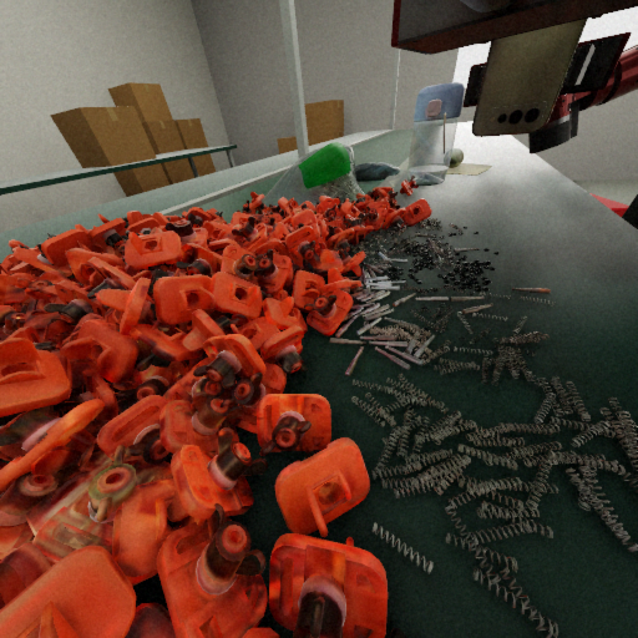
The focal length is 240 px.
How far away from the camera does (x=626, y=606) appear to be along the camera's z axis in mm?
74

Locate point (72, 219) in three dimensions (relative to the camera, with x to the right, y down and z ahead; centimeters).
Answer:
(-57.6, -23.2, 55.8)

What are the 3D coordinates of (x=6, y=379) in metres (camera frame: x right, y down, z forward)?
(-0.121, 0.023, 0.093)

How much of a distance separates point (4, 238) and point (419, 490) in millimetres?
820

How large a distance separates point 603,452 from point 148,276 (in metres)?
0.263

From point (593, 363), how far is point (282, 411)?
0.181 m

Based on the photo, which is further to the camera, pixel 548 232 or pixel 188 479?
pixel 548 232

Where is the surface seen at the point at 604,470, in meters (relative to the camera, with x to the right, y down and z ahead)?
(0.120, 0.063, 0.100)

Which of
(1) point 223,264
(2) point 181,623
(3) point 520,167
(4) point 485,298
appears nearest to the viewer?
(2) point 181,623

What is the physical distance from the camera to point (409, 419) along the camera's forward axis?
0.119 meters

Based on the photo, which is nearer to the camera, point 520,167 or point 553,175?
point 553,175

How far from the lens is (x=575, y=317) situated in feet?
0.553

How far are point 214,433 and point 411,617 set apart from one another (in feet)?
0.319

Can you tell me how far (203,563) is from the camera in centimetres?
7.5

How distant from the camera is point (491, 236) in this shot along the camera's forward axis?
0.921 ft

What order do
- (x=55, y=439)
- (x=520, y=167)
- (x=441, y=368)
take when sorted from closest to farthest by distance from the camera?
(x=55, y=439) → (x=441, y=368) → (x=520, y=167)

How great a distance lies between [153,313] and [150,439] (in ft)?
0.223

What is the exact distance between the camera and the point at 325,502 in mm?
91

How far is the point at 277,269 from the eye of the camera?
0.619 ft

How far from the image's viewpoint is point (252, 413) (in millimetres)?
125

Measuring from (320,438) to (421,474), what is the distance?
1.84 inches

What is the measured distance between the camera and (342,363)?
0.515 feet
